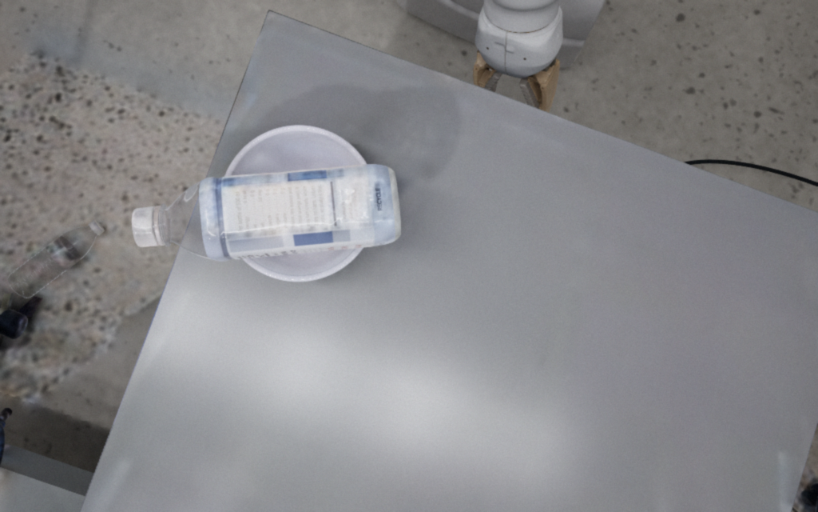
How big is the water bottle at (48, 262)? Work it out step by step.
True span: about 19.5 cm
Endpoints: (14, 290), (99, 224)
Apparent span = sqrt((99 - 14)^2 + (290 - 224)^2) = 108 px
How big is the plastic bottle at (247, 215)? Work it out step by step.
True span: about 18.4 cm
Endpoints: (152, 224), (399, 203)
Apparent span = sqrt((399 - 152)^2 + (224 - 203)^2) = 248 px
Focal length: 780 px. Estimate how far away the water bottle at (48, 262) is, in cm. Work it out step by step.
Depth = focal length * true span / apparent span = 780 * 19.5 / 108 = 140.8 cm
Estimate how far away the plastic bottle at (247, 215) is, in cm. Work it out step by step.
Depth = focal length * true span / apparent span = 780 * 18.4 / 248 = 57.9 cm
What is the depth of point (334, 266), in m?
0.632
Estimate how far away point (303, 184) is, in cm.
57.4
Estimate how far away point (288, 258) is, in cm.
67.3
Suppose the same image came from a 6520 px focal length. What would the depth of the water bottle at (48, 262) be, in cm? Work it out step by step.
Depth = focal length * true span / apparent span = 6520 * 19.5 / 108 = 1177.2 cm
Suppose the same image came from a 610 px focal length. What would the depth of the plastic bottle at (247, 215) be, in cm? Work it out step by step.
Depth = focal length * true span / apparent span = 610 * 18.4 / 248 = 45.3 cm
